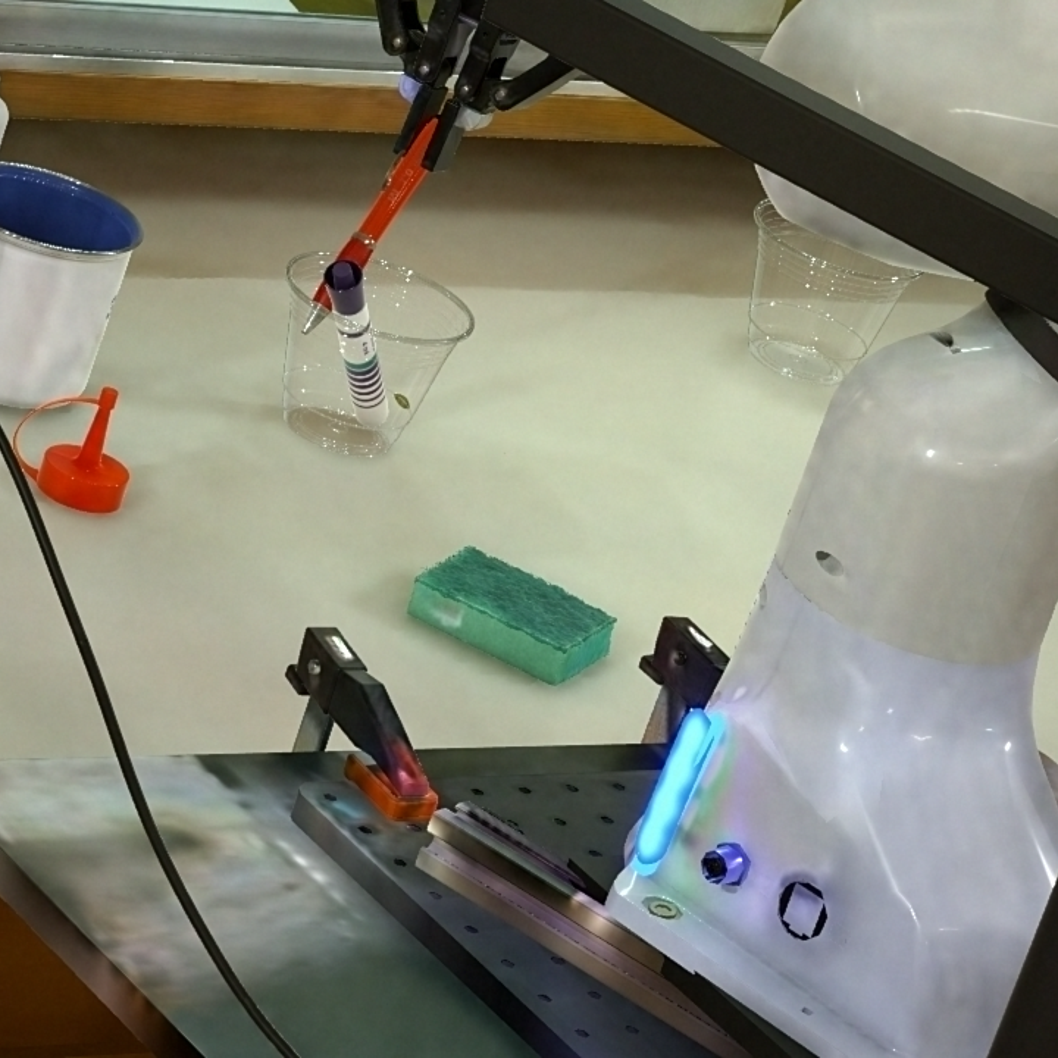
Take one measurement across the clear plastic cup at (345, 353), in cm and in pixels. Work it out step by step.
Real size: about 7.9 cm
Opposite edges: (285, 352), (448, 356)
Size in pixels = sqrt((448 - 285)^2 + (356 - 352)^2) = 163 px
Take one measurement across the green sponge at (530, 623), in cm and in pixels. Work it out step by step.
Real size: about 9.3 cm
Opposite edges: (424, 571), (602, 659)
Size in pixels = sqrt((602 - 424)^2 + (659 - 571)^2) = 199 px
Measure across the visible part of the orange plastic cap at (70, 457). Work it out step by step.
Real size: about 5.2 cm
Opposite edges: (63, 398), (77, 509)
Size in pixels = sqrt((77 - 63)^2 + (509 - 398)^2) = 112 px
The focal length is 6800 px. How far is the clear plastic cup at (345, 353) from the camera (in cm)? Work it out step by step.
Distance = focal length * real size / size in pixels = 6800 * 7.9 / 163 = 329.6 cm
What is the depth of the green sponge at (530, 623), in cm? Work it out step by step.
Distance = focal length * real size / size in pixels = 6800 * 9.3 / 199 = 317.8 cm
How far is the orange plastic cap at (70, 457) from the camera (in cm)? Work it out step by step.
Distance = focal length * real size / size in pixels = 6800 * 5.2 / 112 = 315.7 cm
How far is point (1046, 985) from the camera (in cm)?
217.4
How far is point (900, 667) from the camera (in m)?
2.603
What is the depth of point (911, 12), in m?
2.515
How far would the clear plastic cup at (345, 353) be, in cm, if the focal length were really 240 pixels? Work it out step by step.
Distance = focal length * real size / size in pixels = 240 * 7.9 / 163 = 11.6 cm
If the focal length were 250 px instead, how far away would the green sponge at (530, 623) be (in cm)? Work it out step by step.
Distance = focal length * real size / size in pixels = 250 * 9.3 / 199 = 11.7 cm
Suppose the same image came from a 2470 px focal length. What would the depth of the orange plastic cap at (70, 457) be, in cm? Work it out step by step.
Distance = focal length * real size / size in pixels = 2470 * 5.2 / 112 = 114.7 cm
